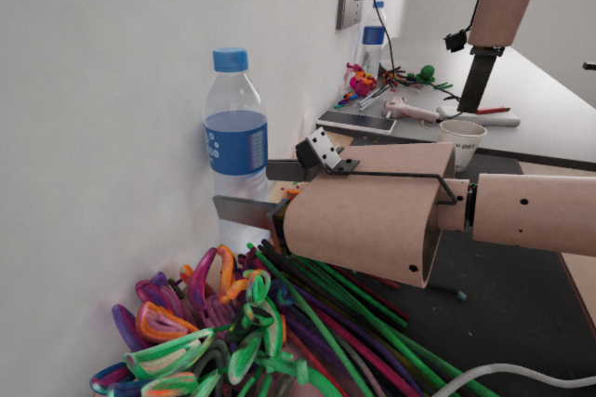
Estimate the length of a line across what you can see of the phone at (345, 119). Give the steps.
Actual span ≈ 16.1 cm
Edge pixels: (319, 116), (393, 127)
Apparent span = √((393 - 319)² + (127 - 116)²) = 75 px
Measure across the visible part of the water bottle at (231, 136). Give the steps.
Actual span ≈ 6.1 cm
Edge pixels: (205, 138), (267, 135)
Apparent span = √((267 - 205)² + (138 - 135)²) = 62 px
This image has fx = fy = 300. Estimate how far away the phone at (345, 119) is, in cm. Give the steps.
Distance = focal length · actual span / apparent span = 300 · 16.1 / 75 = 64.4 cm
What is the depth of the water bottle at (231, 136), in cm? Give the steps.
Distance = focal length · actual span / apparent span = 300 · 6.1 / 62 = 29.5 cm
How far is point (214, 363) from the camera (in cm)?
23.0
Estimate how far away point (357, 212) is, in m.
0.194
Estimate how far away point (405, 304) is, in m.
0.299
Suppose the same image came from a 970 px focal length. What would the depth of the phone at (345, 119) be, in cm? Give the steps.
Distance = focal length · actual span / apparent span = 970 · 16.1 / 75 = 208.2 cm
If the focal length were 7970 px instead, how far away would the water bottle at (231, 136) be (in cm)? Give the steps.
Distance = focal length · actual span / apparent span = 7970 · 6.1 / 62 = 784.1 cm
